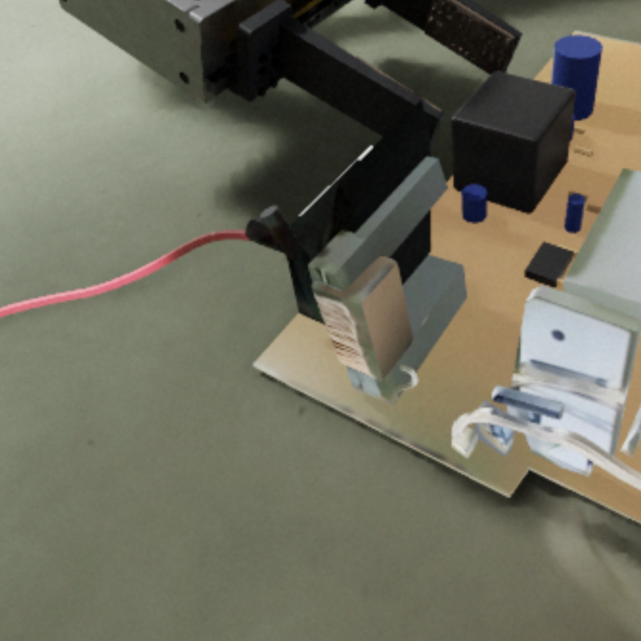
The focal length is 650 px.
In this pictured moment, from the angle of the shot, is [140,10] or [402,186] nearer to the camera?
[402,186]

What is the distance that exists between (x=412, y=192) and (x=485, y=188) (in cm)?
8.9

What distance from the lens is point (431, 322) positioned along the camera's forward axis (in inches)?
9.37

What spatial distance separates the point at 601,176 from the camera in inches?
11.52

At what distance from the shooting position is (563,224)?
278 millimetres

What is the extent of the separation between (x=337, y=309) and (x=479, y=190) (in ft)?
0.392

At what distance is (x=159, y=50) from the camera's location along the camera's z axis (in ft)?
0.924

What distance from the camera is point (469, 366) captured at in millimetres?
241

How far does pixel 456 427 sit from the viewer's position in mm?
211

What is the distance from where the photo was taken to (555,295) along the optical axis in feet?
0.518

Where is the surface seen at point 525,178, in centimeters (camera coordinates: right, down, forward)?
(8.9, -6.1, 27.0)

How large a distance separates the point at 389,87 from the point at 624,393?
0.519 feet

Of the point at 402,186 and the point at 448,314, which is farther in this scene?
the point at 448,314

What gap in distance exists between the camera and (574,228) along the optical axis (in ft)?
0.889

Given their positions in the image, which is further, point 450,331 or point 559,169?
point 559,169

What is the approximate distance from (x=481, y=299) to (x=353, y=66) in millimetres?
109

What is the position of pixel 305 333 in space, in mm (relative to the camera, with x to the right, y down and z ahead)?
(-5, 5, 266)
